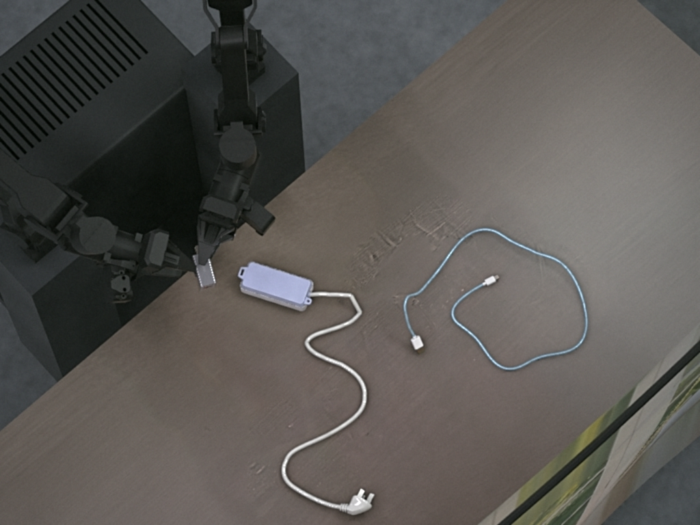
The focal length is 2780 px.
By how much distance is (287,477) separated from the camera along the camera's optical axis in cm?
444.4

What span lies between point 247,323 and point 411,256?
0.291 metres

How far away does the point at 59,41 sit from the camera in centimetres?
478.5

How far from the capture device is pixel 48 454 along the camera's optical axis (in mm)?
4459

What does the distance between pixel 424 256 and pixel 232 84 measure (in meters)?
0.452

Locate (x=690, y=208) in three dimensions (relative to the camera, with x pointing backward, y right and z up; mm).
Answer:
(-4582, 560, 88)

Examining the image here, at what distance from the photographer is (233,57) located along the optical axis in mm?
4314

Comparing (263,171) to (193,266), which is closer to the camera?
(193,266)

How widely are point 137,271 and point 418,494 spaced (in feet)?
1.875

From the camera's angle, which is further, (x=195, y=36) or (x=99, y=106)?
(x=195, y=36)

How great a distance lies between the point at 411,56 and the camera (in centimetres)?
547.3

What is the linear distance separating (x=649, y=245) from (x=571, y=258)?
0.427 feet

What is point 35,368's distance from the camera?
5.277 m

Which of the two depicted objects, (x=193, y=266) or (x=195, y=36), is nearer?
(x=193, y=266)

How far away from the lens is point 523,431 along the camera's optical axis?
4.465m

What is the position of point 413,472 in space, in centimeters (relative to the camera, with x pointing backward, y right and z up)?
(-444.4, 10.2, -33.5)

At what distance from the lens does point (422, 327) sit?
452.1cm
